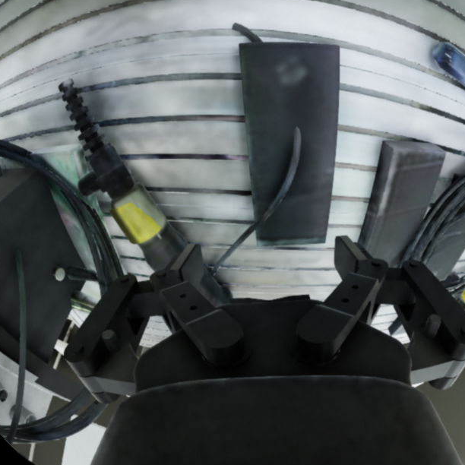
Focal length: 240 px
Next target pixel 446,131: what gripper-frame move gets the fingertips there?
Right by 15.5 cm; up by 9.1 cm; forward by 2.7 cm.

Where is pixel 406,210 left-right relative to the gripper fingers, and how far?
Right by 11.9 cm.

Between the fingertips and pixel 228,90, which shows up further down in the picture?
The fingertips.

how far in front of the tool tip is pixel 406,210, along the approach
3.1 cm.

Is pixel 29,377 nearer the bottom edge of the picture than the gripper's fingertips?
Yes.

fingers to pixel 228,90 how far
11.0 cm.

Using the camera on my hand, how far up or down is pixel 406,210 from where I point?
Up by 1.9 cm.

